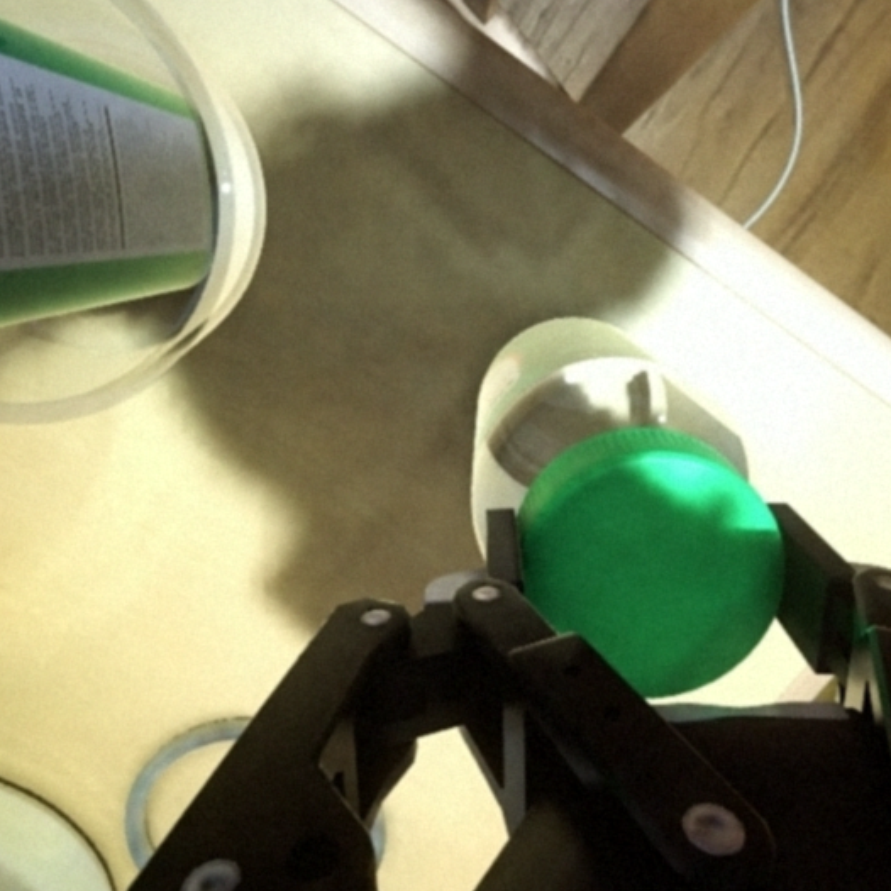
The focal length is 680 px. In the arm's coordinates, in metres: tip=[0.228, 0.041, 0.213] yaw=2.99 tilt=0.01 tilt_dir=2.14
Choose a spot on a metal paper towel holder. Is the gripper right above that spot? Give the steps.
Metal paper towel holder: pixel (227, 729)
Spot straight below the gripper: (571, 403)
Error right in the picture ≈ -0.167 m
Error up in the picture ≈ -0.165 m
Picture right, in the arm's axes = (cos(yaw), sin(yaw)) = (cos(2.99), sin(2.99)) = (-0.989, 0.151)
Picture up, in the arm's axes = (-sin(yaw), cos(yaw)) = (-0.151, -0.989)
Move = error right × picture right + error up × picture up = -0.167 × (-0.989, 0.151) + (-0.165) × (-0.151, -0.989) = (0.190, 0.138) m
New position = tip + move = (0.228, 0.041) + (0.190, 0.138) = (0.418, 0.179) m
Length of the move = √(0.190² + 0.138²) = 0.235 m
Lined up (within 0.02 m)? 0.235 ≥ 0.02, so no
